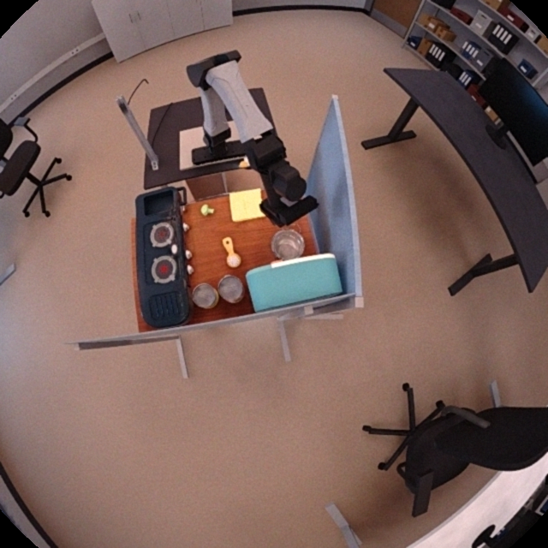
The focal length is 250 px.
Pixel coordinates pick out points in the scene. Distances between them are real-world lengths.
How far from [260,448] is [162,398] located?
0.671m

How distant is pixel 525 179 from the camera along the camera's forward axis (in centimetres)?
93.8

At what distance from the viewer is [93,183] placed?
1.555m

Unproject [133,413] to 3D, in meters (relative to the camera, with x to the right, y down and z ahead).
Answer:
(-0.903, 0.892, 1.245)

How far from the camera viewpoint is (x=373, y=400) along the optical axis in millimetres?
1341

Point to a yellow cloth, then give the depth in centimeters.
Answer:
[242,203], 77.3 centimeters

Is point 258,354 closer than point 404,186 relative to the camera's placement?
Yes

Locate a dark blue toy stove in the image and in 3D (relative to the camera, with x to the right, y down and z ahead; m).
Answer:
(161, 277), at (-0.329, 0.011, 0.676)

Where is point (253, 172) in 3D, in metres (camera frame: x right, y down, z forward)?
(-0.127, -0.612, 1.415)

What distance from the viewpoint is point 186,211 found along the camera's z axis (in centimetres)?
76.9

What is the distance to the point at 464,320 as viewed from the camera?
147.3 centimetres

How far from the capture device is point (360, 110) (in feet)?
5.982

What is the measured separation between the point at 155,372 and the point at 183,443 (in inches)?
19.09

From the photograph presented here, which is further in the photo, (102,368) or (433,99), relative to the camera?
(102,368)

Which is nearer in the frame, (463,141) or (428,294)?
(463,141)

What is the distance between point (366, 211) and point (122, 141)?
2065 millimetres

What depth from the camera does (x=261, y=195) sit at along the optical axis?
2.601ft

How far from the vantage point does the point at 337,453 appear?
1.259m

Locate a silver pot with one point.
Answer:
[288, 239]

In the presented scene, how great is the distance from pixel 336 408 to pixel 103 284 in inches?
66.79
